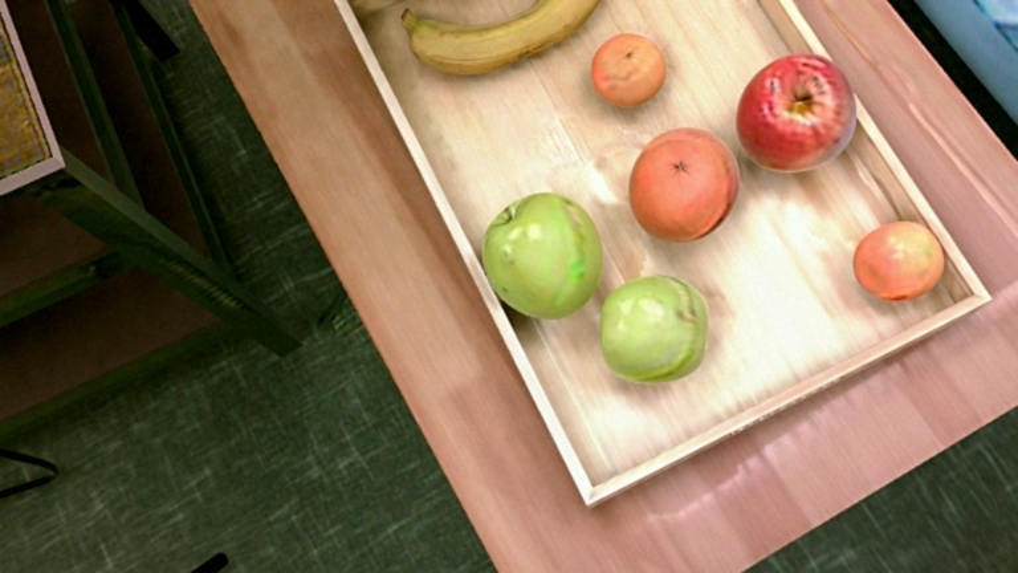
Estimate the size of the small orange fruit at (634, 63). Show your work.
Real size ≈ 5.2 cm
Edges: (601, 97), (655, 43)
Size in pixels = √((655 - 601)² + (97 - 43)²) = 76 px
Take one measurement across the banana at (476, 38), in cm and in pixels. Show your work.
Real size ≈ 12.2 cm
Edges: (409, 43), (575, 33)
Size in pixels = √((575 - 409)² + (43 - 33)²) = 166 px
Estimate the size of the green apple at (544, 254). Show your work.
Real size ≈ 8.3 cm
Edges: (501, 211), (589, 299)
Size in pixels = √((589 - 501)² + (299 - 211)²) = 124 px
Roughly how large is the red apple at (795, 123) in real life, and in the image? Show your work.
Real size ≈ 7.8 cm
Edges: (795, 53), (795, 172)
Size in pixels = 172 - 53 = 119 px
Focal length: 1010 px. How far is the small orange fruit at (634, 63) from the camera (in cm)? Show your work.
Distance from the camera = focal length · real size / size in pixels = 1010 · 5.2 / 76 = 69.1 cm
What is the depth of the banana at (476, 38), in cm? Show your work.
Distance from the camera = focal length · real size / size in pixels = 1010 · 12.2 / 166 = 74.2 cm
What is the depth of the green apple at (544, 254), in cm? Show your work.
Distance from the camera = focal length · real size / size in pixels = 1010 · 8.3 / 124 = 67.6 cm
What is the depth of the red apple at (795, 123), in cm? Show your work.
Distance from the camera = focal length · real size / size in pixels = 1010 · 7.8 / 119 = 66.2 cm
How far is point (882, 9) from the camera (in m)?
0.741
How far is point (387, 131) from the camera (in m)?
0.754
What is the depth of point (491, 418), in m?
0.687
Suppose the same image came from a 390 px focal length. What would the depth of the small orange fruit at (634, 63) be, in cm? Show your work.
Distance from the camera = focal length · real size / size in pixels = 390 · 5.2 / 76 = 26.7 cm
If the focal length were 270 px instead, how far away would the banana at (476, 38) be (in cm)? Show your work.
Distance from the camera = focal length · real size / size in pixels = 270 · 12.2 / 166 = 19.8 cm
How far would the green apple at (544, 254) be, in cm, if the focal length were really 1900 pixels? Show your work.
Distance from the camera = focal length · real size / size in pixels = 1900 · 8.3 / 124 = 127.2 cm
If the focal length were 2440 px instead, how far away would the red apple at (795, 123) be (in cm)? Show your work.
Distance from the camera = focal length · real size / size in pixels = 2440 · 7.8 / 119 = 159.9 cm
